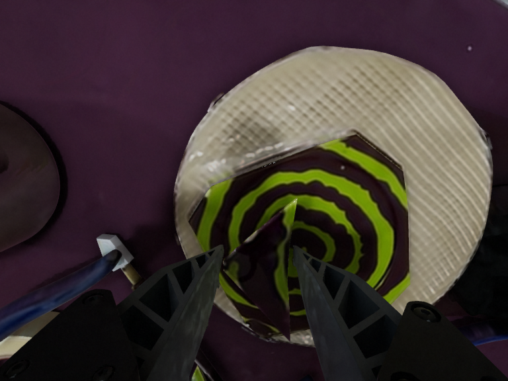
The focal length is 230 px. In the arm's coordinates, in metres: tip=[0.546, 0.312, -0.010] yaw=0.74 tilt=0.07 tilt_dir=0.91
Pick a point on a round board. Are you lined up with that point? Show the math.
Round board: pixel (411, 122)
Where the gripper would land: (255, 239)
Error right in the picture ≈ 0.089 m
Error up in the picture ≈ 0.073 m
Picture right, in the arm's axes = (cos(yaw), sin(yaw)) = (cos(0.74), sin(0.74)) = (0.738, 0.674)
Picture up, in the arm's axes = (-sin(yaw), cos(yaw)) = (-0.674, 0.738)
Move = error right · picture right + error up · picture up = 0.089 · (0.738, 0.674) + 0.073 · (-0.674, 0.738) = (0.016, 0.114) m
Target = tip + move = (0.546, 0.312) + (0.016, 0.114) = (0.562, 0.426) m
Length of the move = √(0.016² + 0.114²) = 0.115 m
Lined up (within 0.02 m)? 0.115 ≥ 0.02, so no
